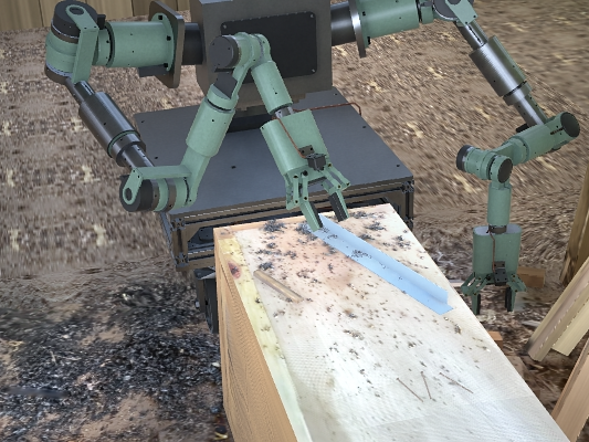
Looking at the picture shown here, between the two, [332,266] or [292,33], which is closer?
[332,266]

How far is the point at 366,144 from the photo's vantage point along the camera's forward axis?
7.719 ft

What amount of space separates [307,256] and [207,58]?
54.1cm

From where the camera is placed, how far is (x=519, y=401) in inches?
57.17

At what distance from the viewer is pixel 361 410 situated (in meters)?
1.440

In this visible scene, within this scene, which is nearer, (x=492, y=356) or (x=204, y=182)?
(x=492, y=356)

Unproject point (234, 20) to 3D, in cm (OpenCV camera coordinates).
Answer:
(-12.2, -41.2, 210.5)

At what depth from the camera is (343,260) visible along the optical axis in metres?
1.814

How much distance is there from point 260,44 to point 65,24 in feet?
1.382

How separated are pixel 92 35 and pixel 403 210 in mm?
755

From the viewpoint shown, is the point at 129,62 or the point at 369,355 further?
the point at 129,62

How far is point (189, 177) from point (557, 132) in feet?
2.810

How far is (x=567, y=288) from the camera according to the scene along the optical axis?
216.3 centimetres

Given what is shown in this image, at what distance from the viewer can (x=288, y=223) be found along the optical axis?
193.9 centimetres

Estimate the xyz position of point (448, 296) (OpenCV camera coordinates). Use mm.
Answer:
(254, 125, 1701)

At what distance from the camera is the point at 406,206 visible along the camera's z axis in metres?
2.238

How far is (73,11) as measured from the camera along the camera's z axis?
6.562 ft

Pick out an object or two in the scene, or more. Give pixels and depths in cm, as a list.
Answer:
- blue-grey angle strip [422, 292]: 171.1 cm
- wooden stick [288, 293]: 170.5 cm
